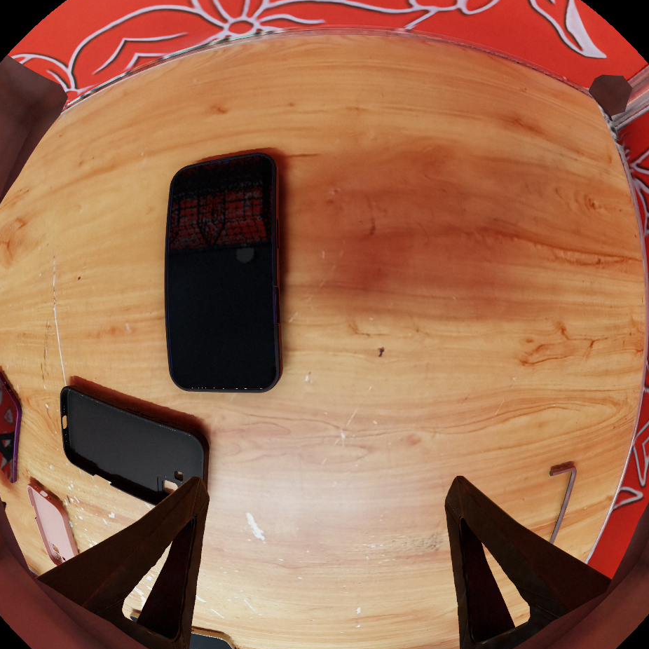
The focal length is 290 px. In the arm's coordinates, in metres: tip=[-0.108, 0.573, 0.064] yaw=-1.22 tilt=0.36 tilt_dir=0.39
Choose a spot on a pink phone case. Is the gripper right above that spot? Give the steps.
Pink phone case: pixel (55, 529)
Going straight down, the gripper lands at: (329, 421)
Offset right in the image ≈ -0.345 m
Offset up in the image ≈ -0.186 m
Image right, in the arm's axes = (cos(yaw), sin(yaw)) = (cos(-1.22), sin(-1.22)) = (0.344, -0.939)
Image up, in the arm's axes = (-sin(yaw), cos(yaw)) = (0.939, 0.344)
Move = offset right × image right + offset up × image up = -0.345 × (0.344, -0.939) + (-0.186) × (0.939, 0.344) = (-0.293, 0.260) m
New position = tip + move = (-0.108, 0.573) + (-0.293, 0.260) = (-0.401, 0.833) m
Distance to move = √((-0.293)² + 0.260²) = 0.392 m
Lined up (within 0.02 m)? 0.392 ≥ 0.02, so no
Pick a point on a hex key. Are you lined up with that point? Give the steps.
Hex key: pixel (572, 468)
Going straight down, the gripper lands at: (329, 421)
Offset right in the image ≈ 0.209 m
Offset up in the image ≈ -0.061 m
Image right, in the arm's axes = (cos(yaw), sin(yaw)) = (cos(-1.22), sin(-1.22)) = (0.344, -0.939)
Image up, in the arm's axes = (-sin(yaw), cos(yaw)) = (0.939, 0.344)
Move = offset right × image right + offset up × image up = 0.209 × (0.344, -0.939) + (-0.061) × (0.939, 0.344) = (0.015, -0.217) m
New position = tip + move = (-0.108, 0.573) + (0.015, -0.217) = (-0.093, 0.356) m
Distance to move = √(0.015² + (-0.217)²) = 0.218 m
Lined up (within 0.02 m)? 0.218 ≥ 0.02, so no
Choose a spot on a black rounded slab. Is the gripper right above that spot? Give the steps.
Black rounded slab: pixel (274, 204)
Going straight down, the gripper lands at: (329, 421)
Offset right in the image ≈ -0.031 m
Offset up in the image ≈ 0.132 m
Image right, in the arm's axes = (cos(yaw), sin(yaw)) = (cos(-1.22), sin(-1.22)) = (0.344, -0.939)
Image up, in the arm's axes = (-sin(yaw), cos(yaw)) = (0.939, 0.344)
Move = offset right × image right + offset up × image up = -0.031 × (0.344, -0.939) + 0.132 × (0.939, 0.344) = (0.113, 0.075) m
New position = tip + move = (-0.108, 0.573) + (0.113, 0.075) = (0.005, 0.648) m
Distance to move = √(0.113² + 0.075²) = 0.136 m
Lined up (within 0.02 m)? 0.136 ≥ 0.02, so no
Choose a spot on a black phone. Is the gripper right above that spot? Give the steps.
Black phone: pixel (3, 425)
Going straight down, the gripper lands at: (329, 421)
Offset right in the image ≈ -0.384 m
Offset up in the image ≈ -0.047 m
Image right, in the arm's axes = (cos(yaw), sin(yaw)) = (cos(-1.22), sin(-1.22)) = (0.344, -0.939)
Image up, in the arm's axes = (-sin(yaw), cos(yaw)) = (0.939, 0.344)
Move = offset right × image right + offset up × image up = -0.384 × (0.344, -0.939) + (-0.047) × (0.939, 0.344) = (-0.176, 0.344) m
New position = tip + move = (-0.108, 0.573) + (-0.176, 0.344) = (-0.284, 0.917) m
Distance to move = √((-0.176)² + 0.344²) = 0.386 m
Lined up (within 0.02 m)? 0.386 ≥ 0.02, so no
